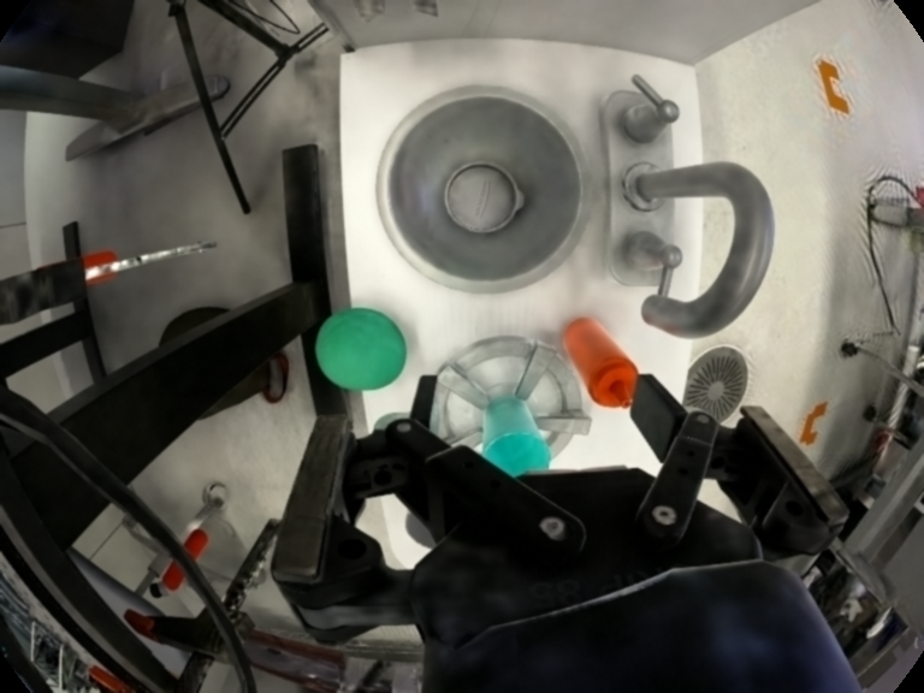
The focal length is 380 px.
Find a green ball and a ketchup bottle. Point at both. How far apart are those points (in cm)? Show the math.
Green ball: pixel (347, 344), depth ≈ 24.9 cm
Ketchup bottle: pixel (591, 337), depth ≈ 25.8 cm
Difference in the image plane ≈ 16.8 cm
Depth difference = 25.8 − 24.9 = 0.9 cm
Distance = √(difference in the image plane² + depth difference²) = √(16.8² + 0.9²) = 16.8 cm
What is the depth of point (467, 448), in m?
0.10
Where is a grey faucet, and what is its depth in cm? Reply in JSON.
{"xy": [718, 177], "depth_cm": 14.6}
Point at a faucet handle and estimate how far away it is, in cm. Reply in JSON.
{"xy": [650, 244], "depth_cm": 23.8}
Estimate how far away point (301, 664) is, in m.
1.01
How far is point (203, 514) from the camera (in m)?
0.84
